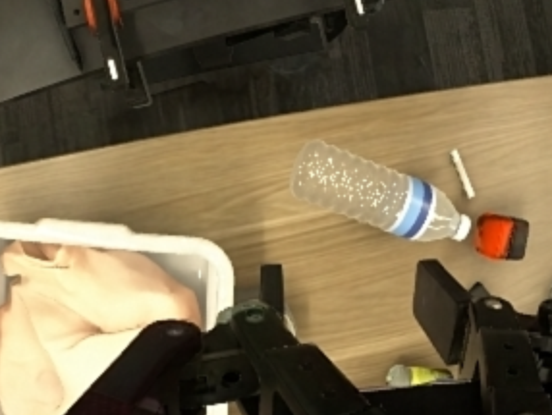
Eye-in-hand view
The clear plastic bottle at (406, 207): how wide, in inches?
2.2

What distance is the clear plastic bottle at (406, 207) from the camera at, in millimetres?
462

